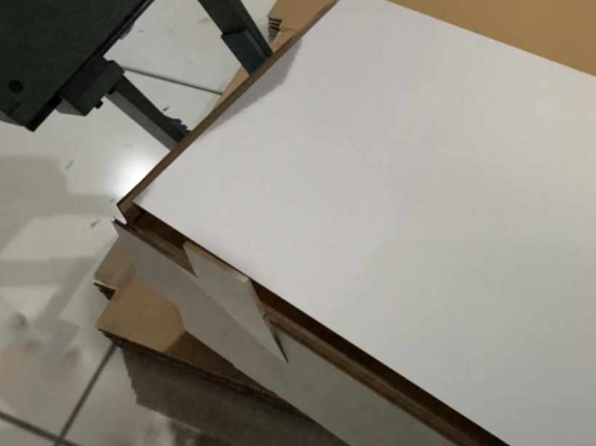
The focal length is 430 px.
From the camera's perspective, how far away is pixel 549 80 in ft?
0.680

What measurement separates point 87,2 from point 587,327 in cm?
21.1

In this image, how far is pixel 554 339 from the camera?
14.0 cm

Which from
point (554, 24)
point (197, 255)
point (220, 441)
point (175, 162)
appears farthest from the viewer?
point (554, 24)

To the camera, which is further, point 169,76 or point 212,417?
point 169,76

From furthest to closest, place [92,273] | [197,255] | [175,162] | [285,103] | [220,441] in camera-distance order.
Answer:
[92,273]
[220,441]
[285,103]
[175,162]
[197,255]

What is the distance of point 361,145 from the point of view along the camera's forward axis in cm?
18.1

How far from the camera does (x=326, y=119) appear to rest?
0.188 m

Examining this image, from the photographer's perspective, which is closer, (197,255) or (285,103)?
(197,255)

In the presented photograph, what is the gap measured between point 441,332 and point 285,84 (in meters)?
0.127

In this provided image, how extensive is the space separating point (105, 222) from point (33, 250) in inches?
2.14

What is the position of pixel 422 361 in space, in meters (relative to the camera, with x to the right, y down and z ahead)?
(0.038, 0.043, 0.135)

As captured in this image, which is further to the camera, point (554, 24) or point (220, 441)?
point (554, 24)

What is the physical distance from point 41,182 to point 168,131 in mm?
214

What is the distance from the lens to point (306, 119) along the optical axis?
187 millimetres

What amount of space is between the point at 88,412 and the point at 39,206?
0.169 meters

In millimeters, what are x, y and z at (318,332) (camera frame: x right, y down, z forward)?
(12, 62, 247)

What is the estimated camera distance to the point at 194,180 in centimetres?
16.8

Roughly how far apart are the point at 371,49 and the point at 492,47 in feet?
0.208

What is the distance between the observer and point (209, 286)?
14.3cm

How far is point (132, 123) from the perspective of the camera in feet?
1.279

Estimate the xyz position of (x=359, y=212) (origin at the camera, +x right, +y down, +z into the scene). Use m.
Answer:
(0.023, -0.004, 0.163)

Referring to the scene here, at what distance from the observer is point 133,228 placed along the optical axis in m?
0.181
